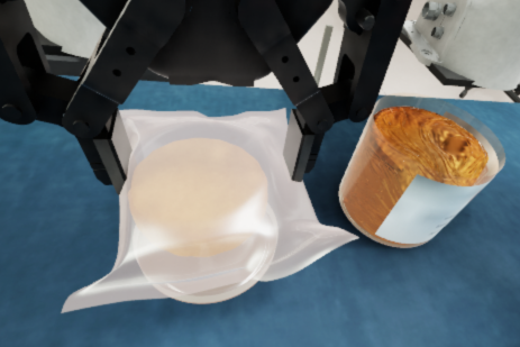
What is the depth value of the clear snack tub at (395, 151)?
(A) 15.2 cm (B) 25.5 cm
A

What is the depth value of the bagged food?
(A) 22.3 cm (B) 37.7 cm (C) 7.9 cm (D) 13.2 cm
D

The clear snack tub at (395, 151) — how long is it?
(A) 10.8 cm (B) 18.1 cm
A

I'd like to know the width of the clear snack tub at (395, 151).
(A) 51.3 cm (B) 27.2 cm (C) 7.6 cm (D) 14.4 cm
C

